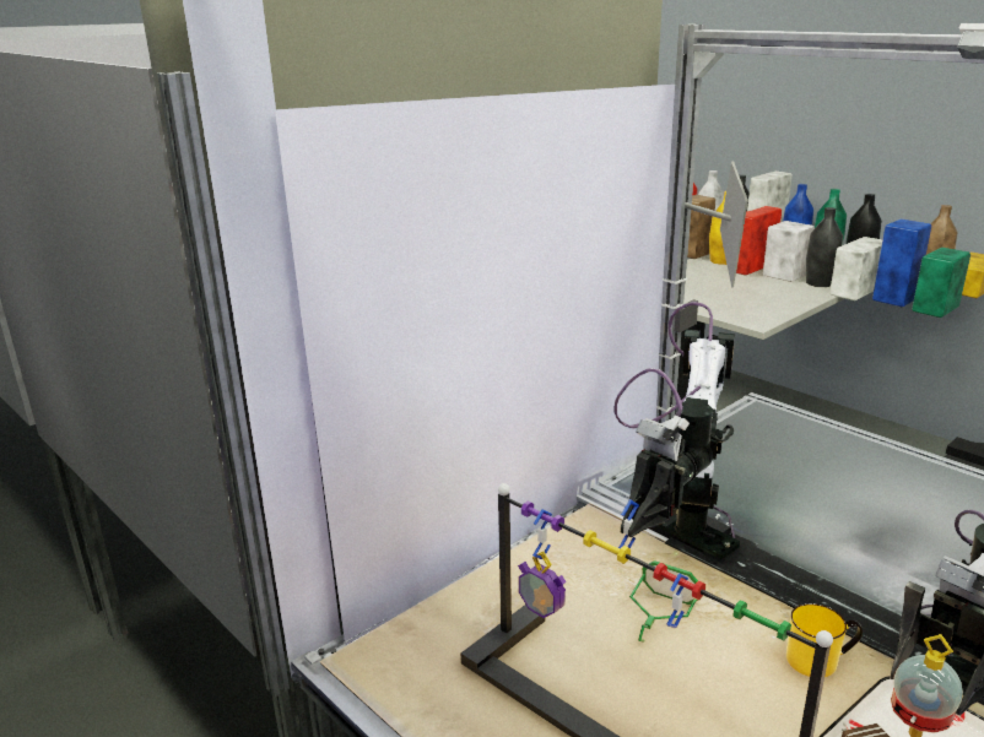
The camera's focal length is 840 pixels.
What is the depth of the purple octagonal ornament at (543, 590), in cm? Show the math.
True size ≈ 8.1 cm
Opposite edges: (530, 567), (556, 611)
Size in the image = √((556 − 530)² + (611 − 567)²) = 51 px
Distance from the camera = focal length × true size / size in the image = 840 × 8.1 / 51 = 133.4 cm
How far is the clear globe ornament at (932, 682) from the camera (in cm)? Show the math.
True size ≈ 8.4 cm
Opposite edges: (892, 694), (957, 676)
Size in the image = √((957 − 892)² + (694 − 676)²) = 67 px
Distance from the camera = focal length × true size / size in the image = 840 × 8.4 / 67 = 105.3 cm
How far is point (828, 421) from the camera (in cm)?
226.3
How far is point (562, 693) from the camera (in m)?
1.39
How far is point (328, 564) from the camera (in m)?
1.49
